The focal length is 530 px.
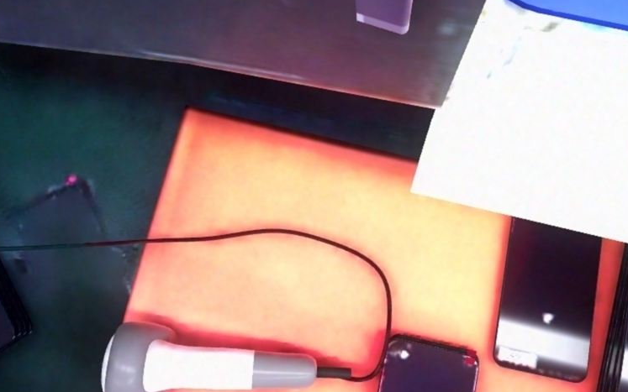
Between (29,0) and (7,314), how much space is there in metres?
0.52

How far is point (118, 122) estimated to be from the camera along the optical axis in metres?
0.58

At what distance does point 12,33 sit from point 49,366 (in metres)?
0.52

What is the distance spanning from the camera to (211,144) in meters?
0.51

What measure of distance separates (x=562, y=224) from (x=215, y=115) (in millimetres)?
418

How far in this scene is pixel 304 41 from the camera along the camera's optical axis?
10.1cm

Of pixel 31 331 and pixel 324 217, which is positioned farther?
pixel 31 331

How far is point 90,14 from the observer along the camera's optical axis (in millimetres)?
111

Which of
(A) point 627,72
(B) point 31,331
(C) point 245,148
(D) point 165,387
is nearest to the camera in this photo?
(A) point 627,72

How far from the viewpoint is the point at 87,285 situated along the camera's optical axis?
1.851ft

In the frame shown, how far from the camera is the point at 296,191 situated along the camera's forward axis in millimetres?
493

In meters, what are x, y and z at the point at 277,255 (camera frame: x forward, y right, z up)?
(0.488, -0.033, -0.054)

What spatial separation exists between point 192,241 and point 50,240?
18.8cm

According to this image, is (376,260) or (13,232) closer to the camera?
(376,260)

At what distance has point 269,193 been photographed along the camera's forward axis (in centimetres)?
49.6

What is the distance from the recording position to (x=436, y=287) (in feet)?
1.53

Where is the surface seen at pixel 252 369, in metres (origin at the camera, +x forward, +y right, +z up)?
(0.411, -0.047, -0.132)
